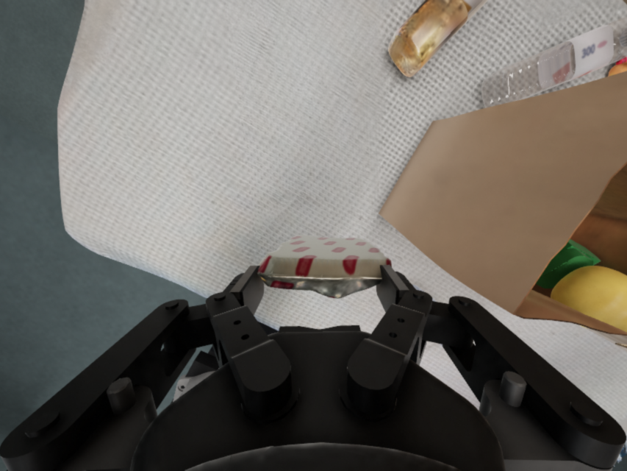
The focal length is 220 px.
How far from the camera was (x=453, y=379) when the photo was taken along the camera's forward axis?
1.533 feet

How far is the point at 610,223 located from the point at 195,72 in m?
0.63

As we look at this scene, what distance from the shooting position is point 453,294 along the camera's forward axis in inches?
16.36

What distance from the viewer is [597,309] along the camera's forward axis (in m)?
0.22

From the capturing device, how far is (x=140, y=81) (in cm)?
34.1

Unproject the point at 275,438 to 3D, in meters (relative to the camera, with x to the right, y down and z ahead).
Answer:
(-0.008, 0.044, 0.049)

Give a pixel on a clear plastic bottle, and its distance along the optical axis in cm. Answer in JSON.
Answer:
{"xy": [505, 83], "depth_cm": 28.0}

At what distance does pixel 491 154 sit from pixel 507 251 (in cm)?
9.8

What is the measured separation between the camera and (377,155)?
35.5 centimetres

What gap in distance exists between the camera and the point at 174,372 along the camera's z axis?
0.09 metres

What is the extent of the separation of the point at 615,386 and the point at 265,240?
2.740 ft

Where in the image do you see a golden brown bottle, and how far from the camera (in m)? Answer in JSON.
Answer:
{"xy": [454, 14], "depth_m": 0.258}

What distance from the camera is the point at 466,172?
7.79 inches

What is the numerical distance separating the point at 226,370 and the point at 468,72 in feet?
1.50

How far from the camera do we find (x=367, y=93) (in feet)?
1.09

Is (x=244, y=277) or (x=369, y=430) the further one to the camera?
(x=244, y=277)

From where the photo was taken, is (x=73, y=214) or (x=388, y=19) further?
(x=73, y=214)

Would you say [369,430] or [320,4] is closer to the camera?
[369,430]

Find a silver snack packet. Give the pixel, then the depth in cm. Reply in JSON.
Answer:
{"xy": [331, 256], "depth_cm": 14.8}

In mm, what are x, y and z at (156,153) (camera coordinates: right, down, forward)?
(-246, -130, 367)
